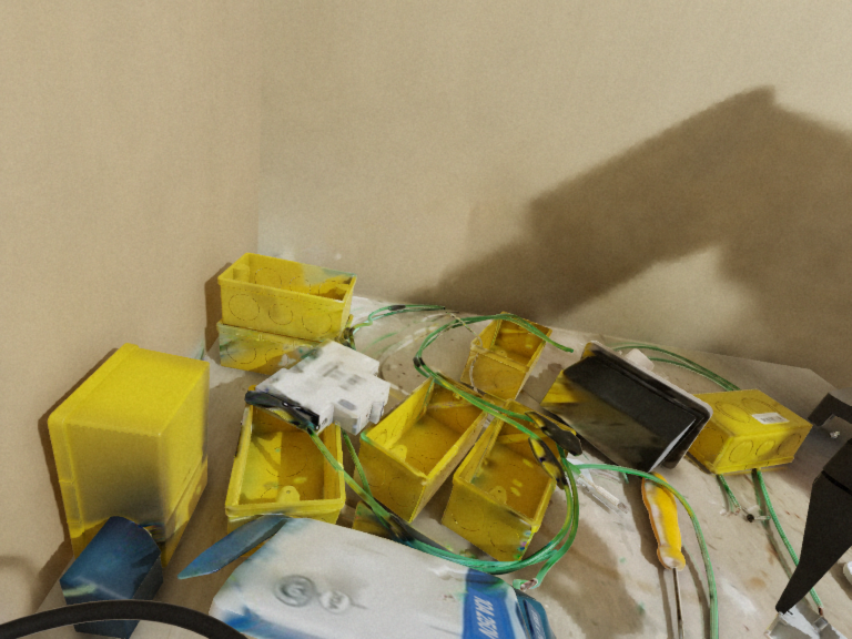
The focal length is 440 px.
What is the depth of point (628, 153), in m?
0.49
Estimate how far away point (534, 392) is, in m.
0.45
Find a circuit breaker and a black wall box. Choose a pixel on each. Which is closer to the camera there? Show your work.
Circuit breaker: pixel (316, 392), depth ≈ 29.2 cm
Black wall box: pixel (655, 407), depth ≈ 35.5 cm
Depths: 29.2 < 35.5
Closer: circuit breaker
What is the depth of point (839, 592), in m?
0.31
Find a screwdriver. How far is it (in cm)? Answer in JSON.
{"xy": [663, 517], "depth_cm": 31.7}
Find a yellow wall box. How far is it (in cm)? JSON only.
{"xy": [389, 472], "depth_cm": 28.3}
